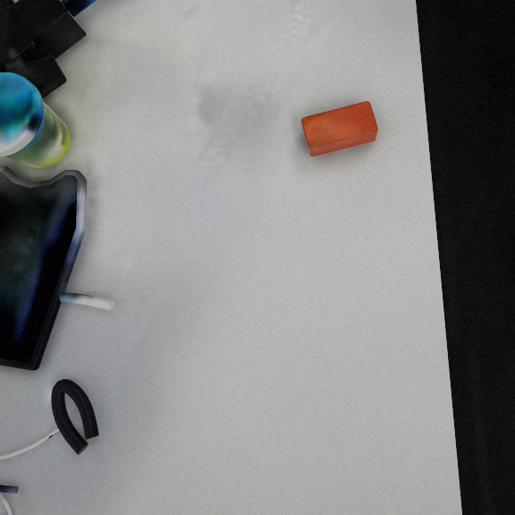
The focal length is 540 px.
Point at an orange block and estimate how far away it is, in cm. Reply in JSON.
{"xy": [346, 125], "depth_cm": 44.4}
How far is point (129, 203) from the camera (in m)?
0.490
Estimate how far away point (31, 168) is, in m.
0.516
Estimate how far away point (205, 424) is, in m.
0.431
